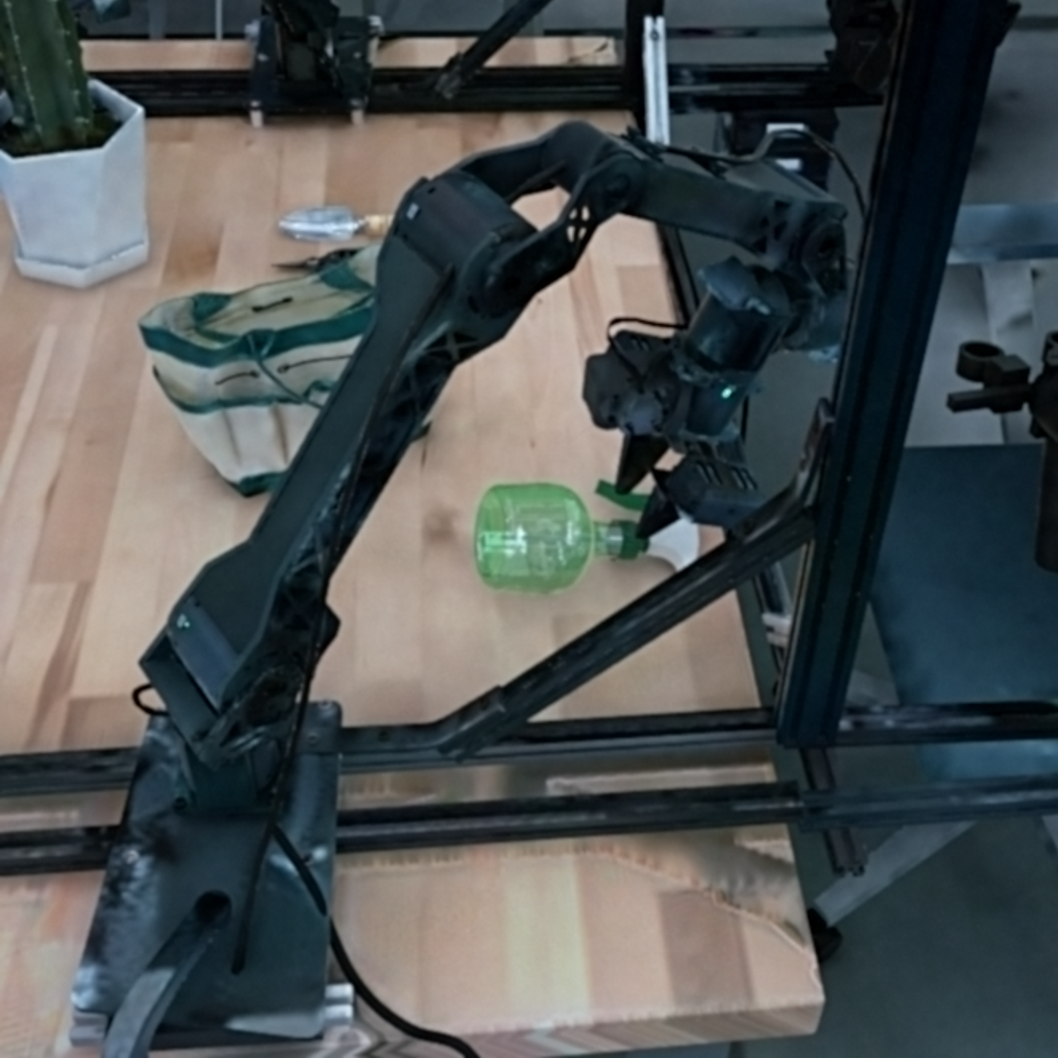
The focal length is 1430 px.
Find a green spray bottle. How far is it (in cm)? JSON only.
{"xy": [512, 553], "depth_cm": 98.5}
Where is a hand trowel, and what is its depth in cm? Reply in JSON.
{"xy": [329, 217], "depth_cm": 138.8}
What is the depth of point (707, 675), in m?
1.000
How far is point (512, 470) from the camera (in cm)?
114.8
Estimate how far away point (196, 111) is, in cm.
153.7
